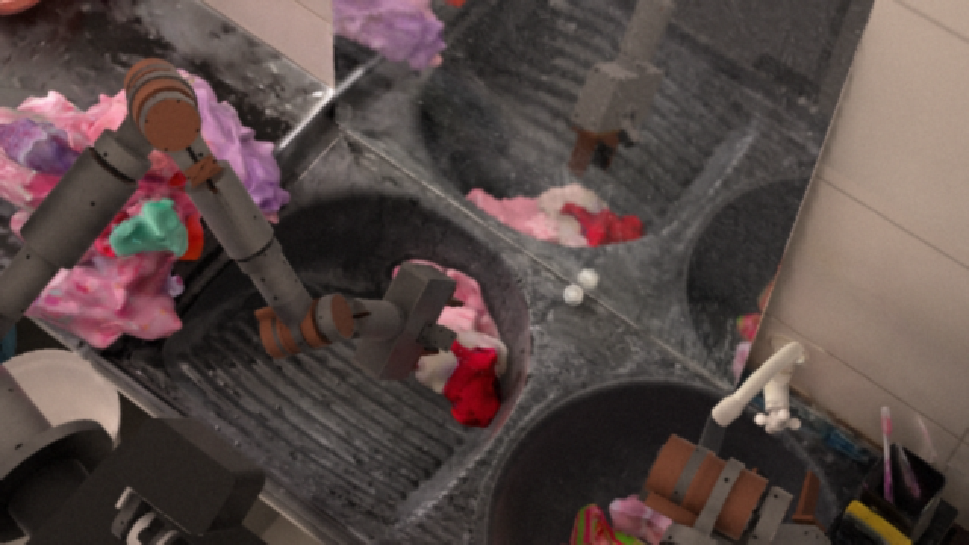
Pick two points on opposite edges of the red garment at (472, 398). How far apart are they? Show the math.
Actual size ≈ 10.2 cm
Edge pixels: (469, 426), (479, 351)
Size in the image = √((479 − 469)² + (426 − 351)²) = 76 px
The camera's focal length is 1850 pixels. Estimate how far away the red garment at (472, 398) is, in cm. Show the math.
Distance = focal length × actual size ÷ size in the image = 1850 × 10.2 ÷ 76 = 248.3 cm
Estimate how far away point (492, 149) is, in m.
2.36
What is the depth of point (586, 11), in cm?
203.1
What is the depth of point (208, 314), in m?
2.49
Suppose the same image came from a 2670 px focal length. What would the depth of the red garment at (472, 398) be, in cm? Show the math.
Distance = focal length × actual size ÷ size in the image = 2670 × 10.2 ÷ 76 = 358.3 cm
